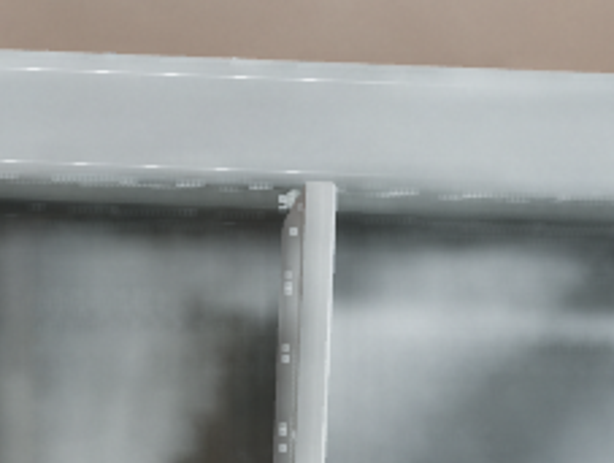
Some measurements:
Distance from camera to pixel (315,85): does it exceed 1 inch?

yep

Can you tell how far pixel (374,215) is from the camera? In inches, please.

3.5 inches

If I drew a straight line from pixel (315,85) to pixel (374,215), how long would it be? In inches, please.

1.3 inches

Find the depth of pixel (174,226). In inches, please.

3.5 inches

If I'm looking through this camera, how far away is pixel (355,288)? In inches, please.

3.5 inches

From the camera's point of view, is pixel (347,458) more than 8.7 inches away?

nope

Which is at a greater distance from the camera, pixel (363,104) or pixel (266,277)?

pixel (266,277)

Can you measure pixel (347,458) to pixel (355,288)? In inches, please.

0.6 inches

